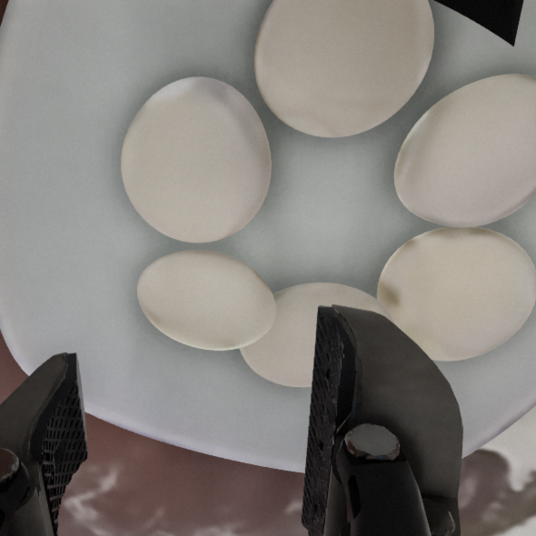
<question>For the fingers to point straight at the spot at (533, 90), how much horizontal and vertical travel is needed? Reply in plain English.</question>
<answer>Aiming the tool tip at the spot at (533, 90) without moving forward requires 7.9 centimeters to the right and 6.1 centimeters up.</answer>
<question>Is 4 centimeters more than the distance from the fingertips to the spot at (3, 148)? Yes or no?</question>
<answer>No</answer>
<question>Estimate the left/right move needed to align the gripper with the spot at (213, 340). Reply in plain English.</question>
<answer>The side offset from the fingertips to the spot at (213, 340) works out to 0.2 centimeters to the right.</answer>
